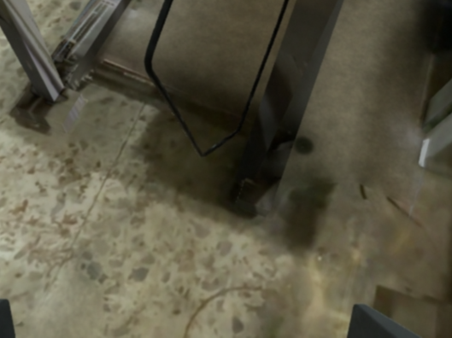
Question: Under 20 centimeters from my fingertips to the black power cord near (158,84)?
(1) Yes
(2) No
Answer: 2

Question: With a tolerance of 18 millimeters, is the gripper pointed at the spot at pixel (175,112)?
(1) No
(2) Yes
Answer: 1

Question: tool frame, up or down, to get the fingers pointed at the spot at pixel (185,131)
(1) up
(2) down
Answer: 2

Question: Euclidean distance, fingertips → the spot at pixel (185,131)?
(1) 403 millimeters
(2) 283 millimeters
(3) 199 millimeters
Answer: 1

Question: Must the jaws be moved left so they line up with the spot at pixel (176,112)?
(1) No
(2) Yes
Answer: 2

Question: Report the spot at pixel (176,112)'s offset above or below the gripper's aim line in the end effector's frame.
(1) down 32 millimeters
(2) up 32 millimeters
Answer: 1

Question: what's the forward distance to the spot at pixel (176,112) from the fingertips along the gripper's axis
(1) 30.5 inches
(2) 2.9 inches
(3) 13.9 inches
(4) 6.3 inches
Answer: 3

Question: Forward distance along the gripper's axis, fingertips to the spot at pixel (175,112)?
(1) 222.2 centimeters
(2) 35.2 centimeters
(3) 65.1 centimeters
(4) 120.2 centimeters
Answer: 2

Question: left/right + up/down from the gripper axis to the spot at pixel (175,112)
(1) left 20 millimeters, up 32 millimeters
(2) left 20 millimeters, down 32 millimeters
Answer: 2

